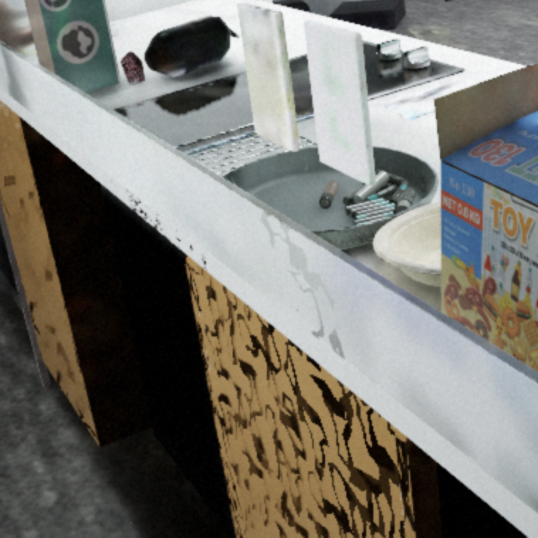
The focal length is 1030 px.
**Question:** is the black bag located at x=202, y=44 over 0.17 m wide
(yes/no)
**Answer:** no

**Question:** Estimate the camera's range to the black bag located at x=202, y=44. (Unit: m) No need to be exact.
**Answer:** The range from the camera to the black bag located at x=202, y=44 is 1.8 m.

